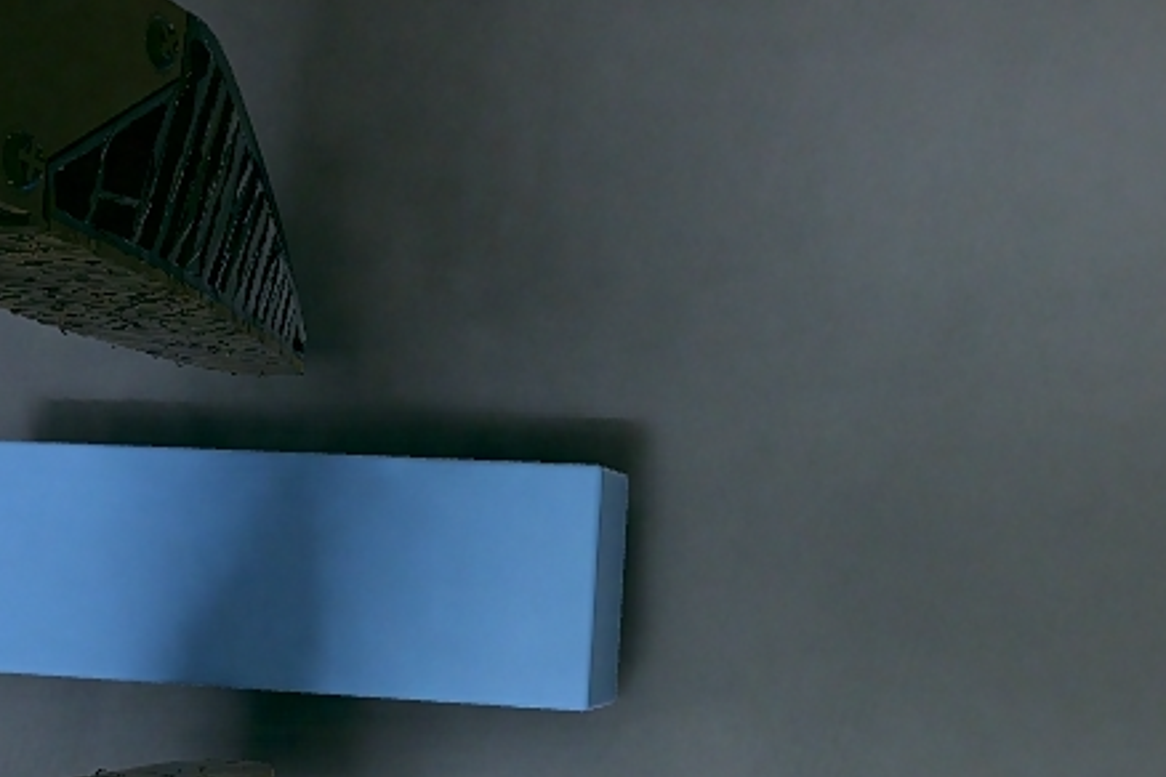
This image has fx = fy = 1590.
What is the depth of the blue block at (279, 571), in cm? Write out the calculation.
Physical span ≈ 2.8 cm
Opposite edges: (273, 688), (287, 452)
Span in pixels = sqrt((287 - 273)^2 + (688 - 452)^2) = 236 px
Distance from the camera = focal length * physical span / span in pixels = 1590 * 2.8 / 236 = 18.9 cm
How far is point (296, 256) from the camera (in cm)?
20.7
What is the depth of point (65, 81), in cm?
13.1
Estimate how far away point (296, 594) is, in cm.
18.8
